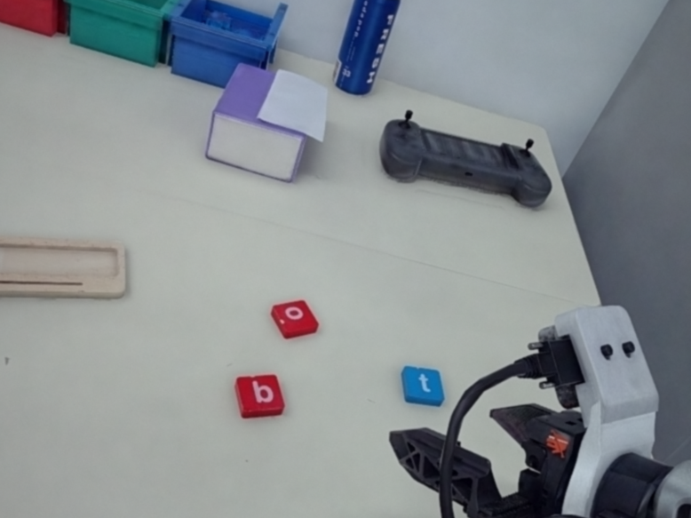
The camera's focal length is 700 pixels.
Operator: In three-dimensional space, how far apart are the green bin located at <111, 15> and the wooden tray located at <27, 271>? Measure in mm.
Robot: approximately 384 mm
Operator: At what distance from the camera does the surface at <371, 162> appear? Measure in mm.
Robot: approximately 836 mm
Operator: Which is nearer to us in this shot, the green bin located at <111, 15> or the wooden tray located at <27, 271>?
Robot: the wooden tray
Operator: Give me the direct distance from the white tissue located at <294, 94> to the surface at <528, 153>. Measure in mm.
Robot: approximately 309 mm
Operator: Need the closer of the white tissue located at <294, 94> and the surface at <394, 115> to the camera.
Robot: the white tissue located at <294, 94>
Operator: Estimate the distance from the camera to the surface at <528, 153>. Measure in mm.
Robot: approximately 878 mm
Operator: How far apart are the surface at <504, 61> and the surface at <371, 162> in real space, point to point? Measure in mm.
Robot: approximately 305 mm
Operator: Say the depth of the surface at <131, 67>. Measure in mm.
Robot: approximately 846 mm
